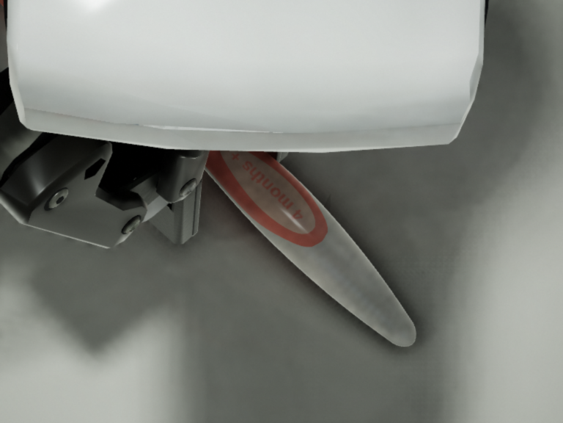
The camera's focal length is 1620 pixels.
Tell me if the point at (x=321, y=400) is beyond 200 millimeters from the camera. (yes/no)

Yes

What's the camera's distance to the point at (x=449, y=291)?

431 millimeters

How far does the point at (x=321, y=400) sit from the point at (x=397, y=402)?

20 millimeters

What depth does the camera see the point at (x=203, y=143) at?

221 millimeters

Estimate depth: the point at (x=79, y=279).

426 millimeters

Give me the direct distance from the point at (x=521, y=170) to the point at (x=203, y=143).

239 millimeters

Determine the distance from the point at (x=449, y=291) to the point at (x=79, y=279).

98 millimeters

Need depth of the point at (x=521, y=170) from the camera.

447 millimeters

